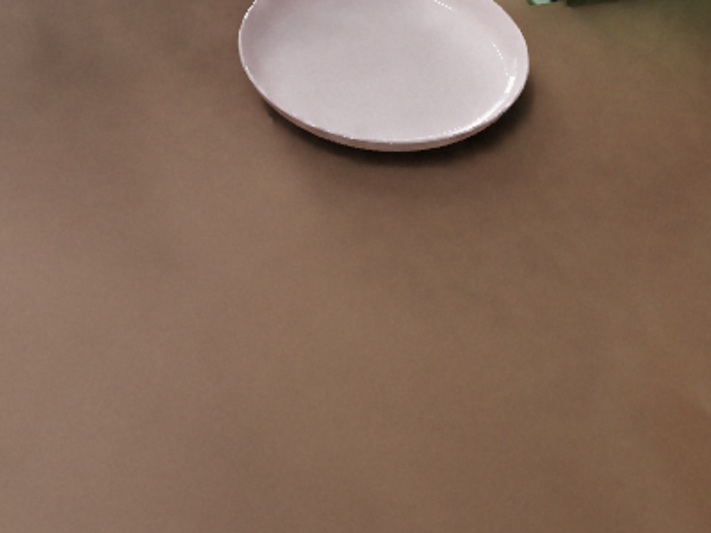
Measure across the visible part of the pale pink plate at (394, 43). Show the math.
Real span ≈ 18.5 cm
Edges: (240, 56), (528, 56)
Span in the image = 528 − 240 = 288 px
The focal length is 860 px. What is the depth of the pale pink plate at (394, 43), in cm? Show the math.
Distance = focal length × real span ÷ span in the image = 860 × 18.5 ÷ 288 = 55.2 cm
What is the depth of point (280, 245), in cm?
45.9
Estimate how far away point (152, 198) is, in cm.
47.0
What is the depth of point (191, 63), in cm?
54.7
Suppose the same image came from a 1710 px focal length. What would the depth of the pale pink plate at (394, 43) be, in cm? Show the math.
Distance = focal length × real span ÷ span in the image = 1710 × 18.5 ÷ 288 = 109.8 cm
